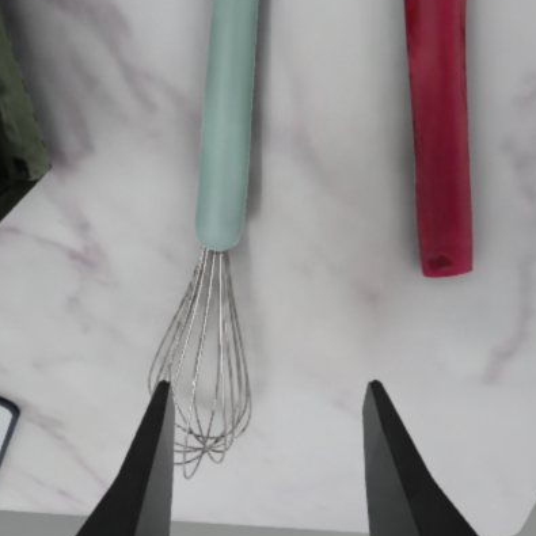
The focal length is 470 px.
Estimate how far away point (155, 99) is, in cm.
19.7
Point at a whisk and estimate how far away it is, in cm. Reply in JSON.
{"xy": [230, 49], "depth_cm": 16.4}
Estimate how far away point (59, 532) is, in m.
1.27
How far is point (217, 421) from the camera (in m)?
0.34
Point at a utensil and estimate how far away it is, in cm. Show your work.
Location: (447, 106)
Edge pixels: (412, 129), (467, 127)
Span in the image = sqrt((467 - 412)^2 + (129 - 127)^2) = 55 px
Actual span: about 2.0 cm
Depth = focal length * actual span / span in the image = 470 * 2.0 / 55 = 17.1 cm
